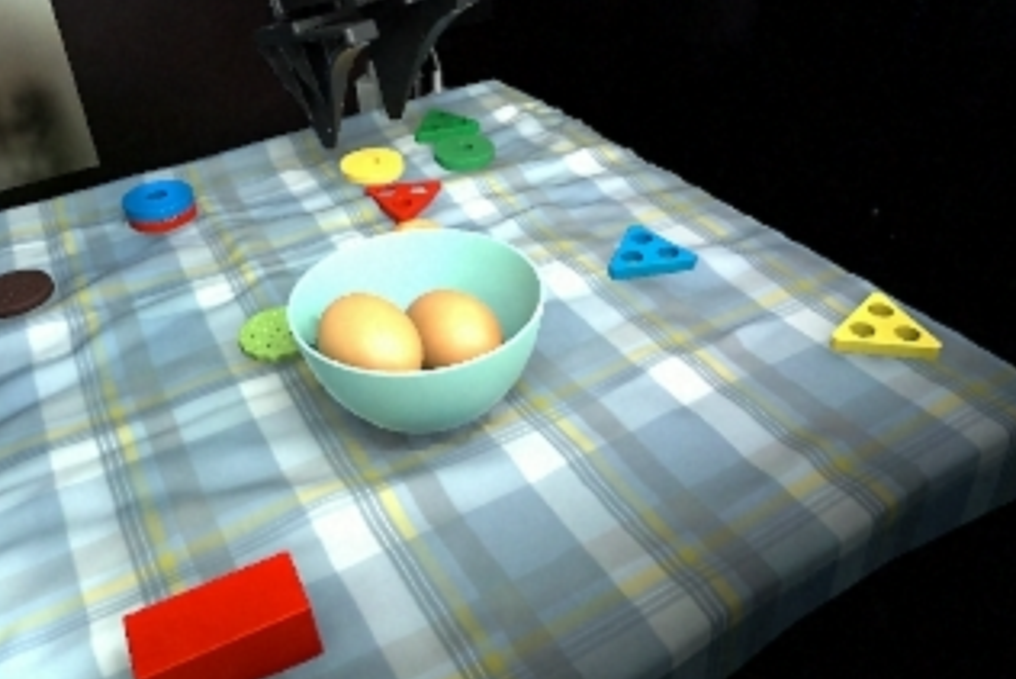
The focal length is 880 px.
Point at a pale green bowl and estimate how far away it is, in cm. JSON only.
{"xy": [458, 268], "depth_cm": 45.7}
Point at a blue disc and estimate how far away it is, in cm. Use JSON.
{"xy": [149, 207], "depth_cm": 56.9}
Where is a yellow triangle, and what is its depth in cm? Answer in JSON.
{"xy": [885, 320], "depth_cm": 45.7}
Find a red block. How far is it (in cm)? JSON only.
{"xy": [252, 641], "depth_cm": 30.1}
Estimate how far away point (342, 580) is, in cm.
34.9
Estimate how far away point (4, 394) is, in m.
0.45
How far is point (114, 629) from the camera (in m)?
0.33
